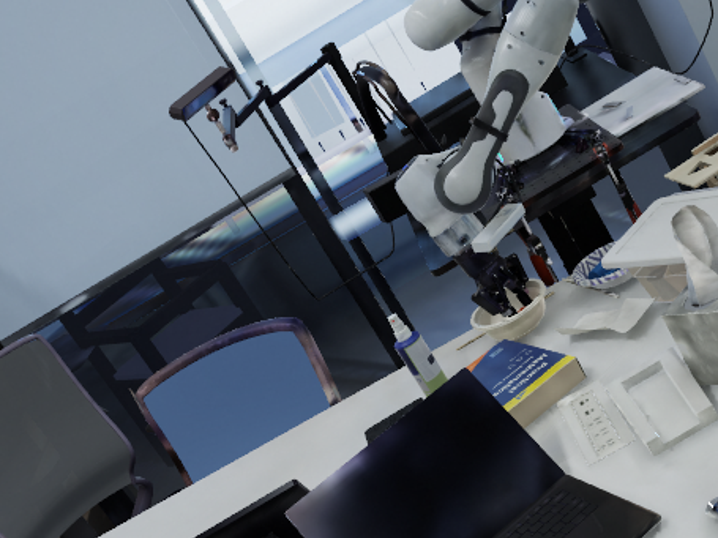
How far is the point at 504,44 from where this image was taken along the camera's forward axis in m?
2.141

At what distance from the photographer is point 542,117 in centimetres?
251.7

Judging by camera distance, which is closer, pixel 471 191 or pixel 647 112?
pixel 471 191

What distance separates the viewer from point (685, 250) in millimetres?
1727

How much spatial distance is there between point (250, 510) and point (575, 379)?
0.571 meters

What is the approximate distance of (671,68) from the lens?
12.754ft

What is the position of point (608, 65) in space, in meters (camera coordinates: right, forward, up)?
(0.599, 3.006, 0.489)

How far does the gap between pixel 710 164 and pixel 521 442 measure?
0.682 metres

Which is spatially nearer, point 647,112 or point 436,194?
point 436,194

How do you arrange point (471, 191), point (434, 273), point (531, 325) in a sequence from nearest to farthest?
1. point (471, 191)
2. point (531, 325)
3. point (434, 273)

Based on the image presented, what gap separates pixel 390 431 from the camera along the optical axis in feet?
5.981

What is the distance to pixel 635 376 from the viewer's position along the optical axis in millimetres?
1905

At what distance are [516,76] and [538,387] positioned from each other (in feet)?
1.726

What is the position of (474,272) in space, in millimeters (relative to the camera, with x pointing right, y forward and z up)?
(210, 2283, -6)

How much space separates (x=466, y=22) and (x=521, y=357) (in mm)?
684

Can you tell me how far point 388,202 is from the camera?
2.836 metres

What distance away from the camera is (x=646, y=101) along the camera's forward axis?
8.473 feet
